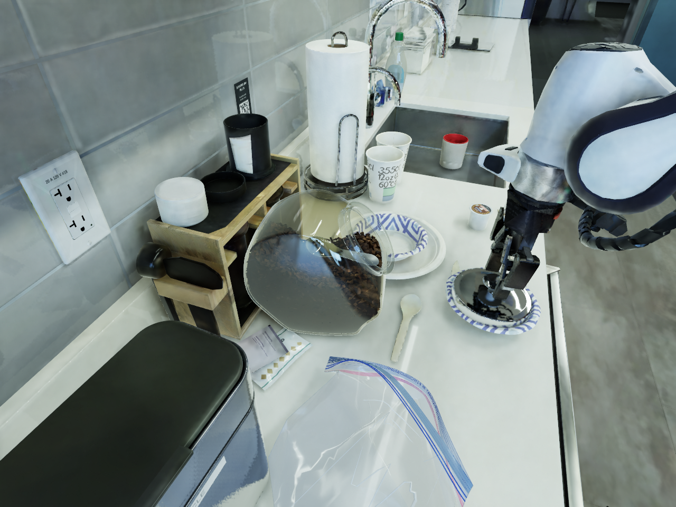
Which is farther out, the coffee pod located at 484,210 or the coffee container located at 319,278?
=> The coffee pod
does the surface at 204,220 sit further than 30 centimeters away from the lens
Reply YES or NO.
=> YES
The patterned bowl located at 529,321 vs the paper cup located at 381,182, which is nearer the lens?
=> The patterned bowl
Looking at this photo, would you say the surface at 610,307 is nearer to the camera than the surface at 604,196? Reply YES or NO.
=> NO
